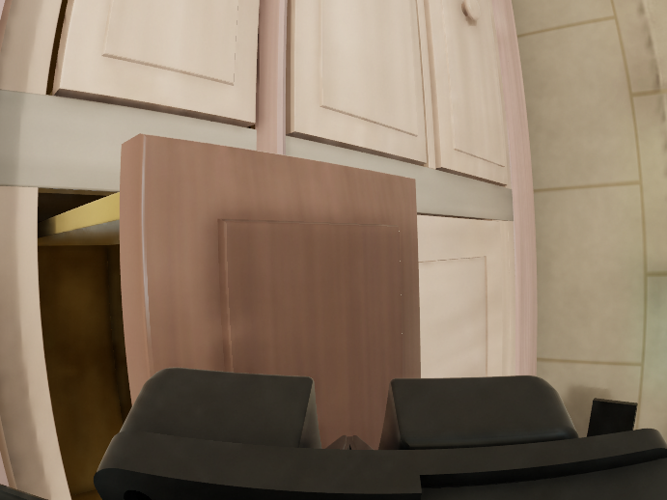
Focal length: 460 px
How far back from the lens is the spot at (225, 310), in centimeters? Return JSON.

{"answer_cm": 14.6}

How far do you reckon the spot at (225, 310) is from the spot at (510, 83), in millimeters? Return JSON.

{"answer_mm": 755}

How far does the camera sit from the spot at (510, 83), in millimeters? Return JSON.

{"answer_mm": 740}

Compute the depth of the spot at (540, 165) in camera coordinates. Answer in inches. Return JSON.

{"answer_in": 31.3}

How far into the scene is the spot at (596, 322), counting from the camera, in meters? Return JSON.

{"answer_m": 0.727}

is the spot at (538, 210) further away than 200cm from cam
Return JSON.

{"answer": false}

